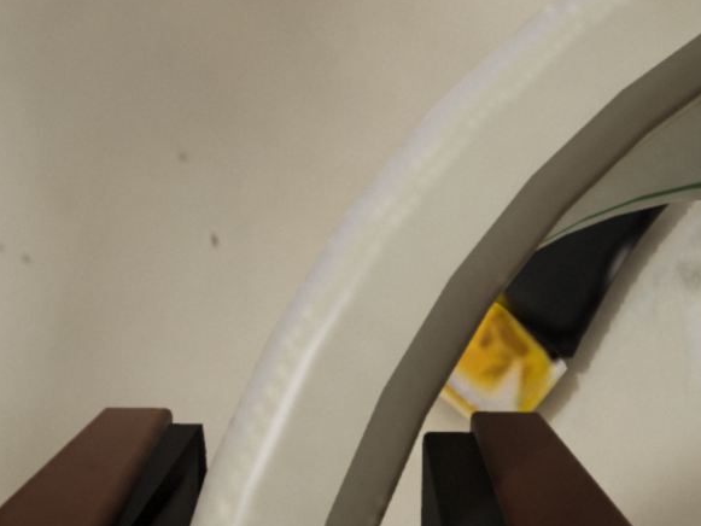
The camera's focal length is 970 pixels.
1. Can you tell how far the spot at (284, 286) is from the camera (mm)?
268 mm
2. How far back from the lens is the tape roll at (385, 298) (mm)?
38 mm
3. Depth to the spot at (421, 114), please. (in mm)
280 mm
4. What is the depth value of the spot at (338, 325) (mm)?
38 mm
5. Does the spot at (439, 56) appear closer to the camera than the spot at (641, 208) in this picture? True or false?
False
